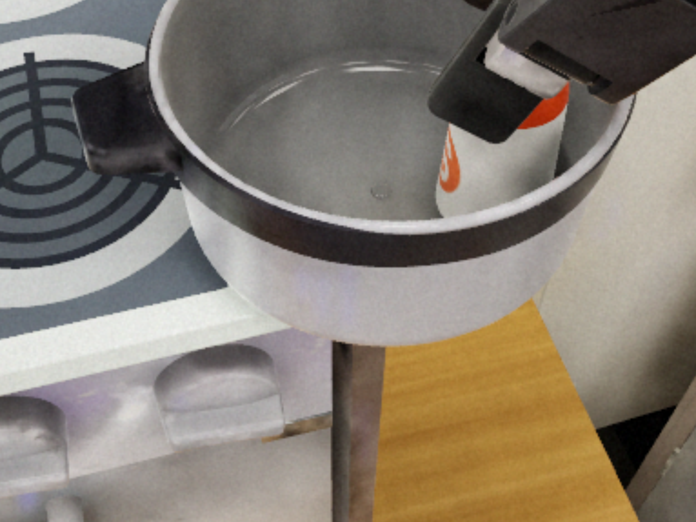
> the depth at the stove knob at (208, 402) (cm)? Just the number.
31.6
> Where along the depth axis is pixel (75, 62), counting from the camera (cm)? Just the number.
34.3
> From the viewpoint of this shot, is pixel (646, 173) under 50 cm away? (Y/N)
N
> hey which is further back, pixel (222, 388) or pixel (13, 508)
pixel (13, 508)
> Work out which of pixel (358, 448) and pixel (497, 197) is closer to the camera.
pixel (497, 197)
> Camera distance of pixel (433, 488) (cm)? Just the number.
81.3
